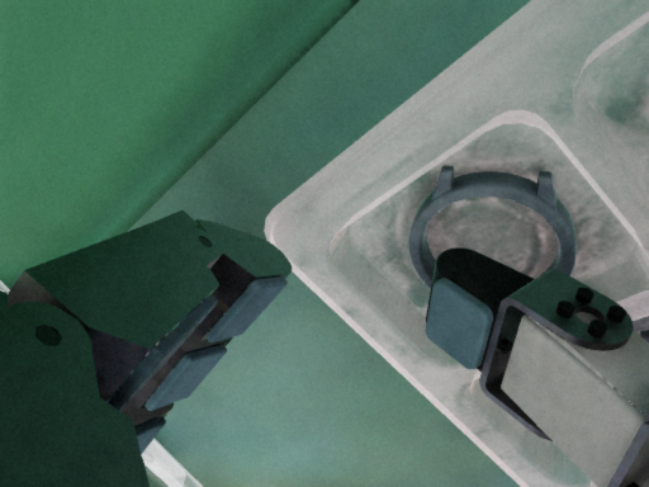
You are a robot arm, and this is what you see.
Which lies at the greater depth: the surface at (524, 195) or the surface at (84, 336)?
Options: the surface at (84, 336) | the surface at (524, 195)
the surface at (524, 195)
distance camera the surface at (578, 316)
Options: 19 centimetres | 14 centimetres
14 centimetres
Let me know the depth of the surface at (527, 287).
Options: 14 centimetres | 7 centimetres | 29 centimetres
14 centimetres
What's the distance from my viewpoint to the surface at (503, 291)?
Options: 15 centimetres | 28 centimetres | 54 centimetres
15 centimetres
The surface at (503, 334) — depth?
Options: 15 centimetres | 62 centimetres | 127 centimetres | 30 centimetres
15 centimetres
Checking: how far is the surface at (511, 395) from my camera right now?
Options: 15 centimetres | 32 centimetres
15 centimetres
